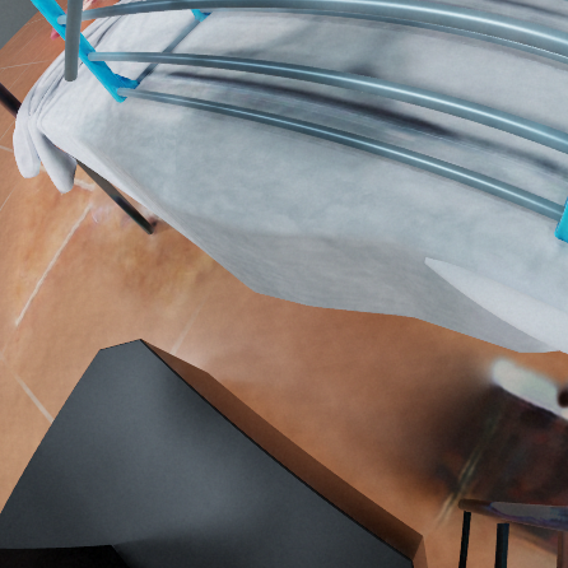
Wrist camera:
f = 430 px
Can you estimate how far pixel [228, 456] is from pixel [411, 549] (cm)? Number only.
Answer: 25.2
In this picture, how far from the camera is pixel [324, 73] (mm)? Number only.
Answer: 284
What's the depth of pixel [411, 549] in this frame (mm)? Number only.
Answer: 430
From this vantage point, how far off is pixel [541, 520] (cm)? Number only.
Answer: 26.0
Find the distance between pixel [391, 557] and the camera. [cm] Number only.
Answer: 39.0
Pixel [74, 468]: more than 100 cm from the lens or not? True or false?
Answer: false
